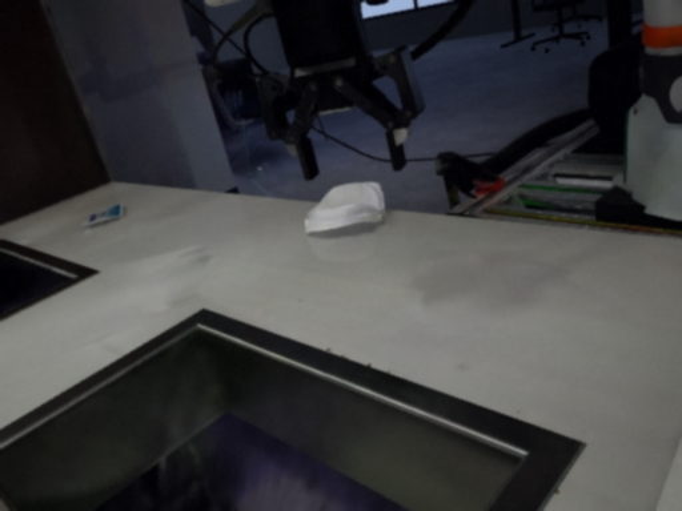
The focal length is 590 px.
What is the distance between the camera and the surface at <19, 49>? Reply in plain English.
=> The depth of the surface at <19, 49> is 82.9 cm.
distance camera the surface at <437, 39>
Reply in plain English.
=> The camera sees the surface at <437, 39> at a depth of 63.4 cm.
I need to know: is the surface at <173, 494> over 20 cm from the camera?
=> yep
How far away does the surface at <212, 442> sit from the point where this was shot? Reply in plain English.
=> The range from the camera to the surface at <212, 442> is 53.8 cm.
